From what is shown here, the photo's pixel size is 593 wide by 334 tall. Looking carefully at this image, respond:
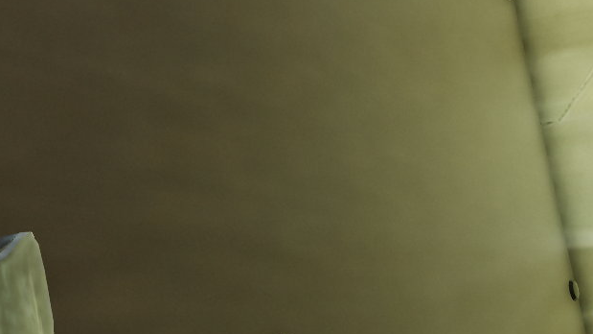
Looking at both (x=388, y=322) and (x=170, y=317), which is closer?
(x=170, y=317)

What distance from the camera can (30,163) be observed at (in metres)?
0.186

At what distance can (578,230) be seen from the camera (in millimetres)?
461

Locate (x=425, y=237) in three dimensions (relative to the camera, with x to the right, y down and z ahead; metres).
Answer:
(0.041, 0.022, 0.328)

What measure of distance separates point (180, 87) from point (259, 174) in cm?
3.2

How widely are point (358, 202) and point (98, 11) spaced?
4.22 inches

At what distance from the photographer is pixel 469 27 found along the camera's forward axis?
415mm

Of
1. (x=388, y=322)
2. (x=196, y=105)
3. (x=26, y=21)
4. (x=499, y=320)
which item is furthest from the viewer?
(x=499, y=320)

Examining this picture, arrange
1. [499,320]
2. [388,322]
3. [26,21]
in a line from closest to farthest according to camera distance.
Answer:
[26,21] < [388,322] < [499,320]

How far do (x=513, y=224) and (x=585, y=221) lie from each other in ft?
0.229

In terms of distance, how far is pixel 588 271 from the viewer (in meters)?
0.458

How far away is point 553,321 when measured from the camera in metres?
0.421

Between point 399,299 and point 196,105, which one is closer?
point 196,105

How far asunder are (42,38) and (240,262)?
0.226 ft

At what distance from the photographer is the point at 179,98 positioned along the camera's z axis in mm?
230

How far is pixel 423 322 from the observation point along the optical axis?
12.30 inches

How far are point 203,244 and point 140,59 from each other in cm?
4.1

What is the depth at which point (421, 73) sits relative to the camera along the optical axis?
0.358 metres

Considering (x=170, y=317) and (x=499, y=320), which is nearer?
(x=170, y=317)

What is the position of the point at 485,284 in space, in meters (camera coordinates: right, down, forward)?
(0.066, 0.041, 0.364)

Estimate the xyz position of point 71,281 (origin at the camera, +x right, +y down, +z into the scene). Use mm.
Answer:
(-40, 20, 188)

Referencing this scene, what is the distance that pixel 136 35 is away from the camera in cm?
22.2

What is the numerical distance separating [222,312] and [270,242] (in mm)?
28
